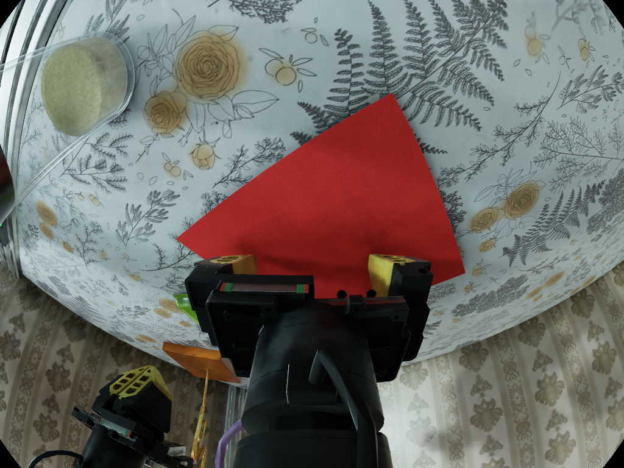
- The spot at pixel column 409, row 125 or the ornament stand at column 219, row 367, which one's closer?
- the spot at pixel column 409, row 125
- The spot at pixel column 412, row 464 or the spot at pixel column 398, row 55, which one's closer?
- the spot at pixel column 398, row 55
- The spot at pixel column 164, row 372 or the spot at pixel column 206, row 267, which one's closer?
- the spot at pixel column 206, row 267
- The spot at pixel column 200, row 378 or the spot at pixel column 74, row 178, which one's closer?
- the spot at pixel column 74, row 178
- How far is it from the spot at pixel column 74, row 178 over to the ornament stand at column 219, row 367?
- 16.7 inches
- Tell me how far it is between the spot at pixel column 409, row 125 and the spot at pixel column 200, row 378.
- 32.7 inches
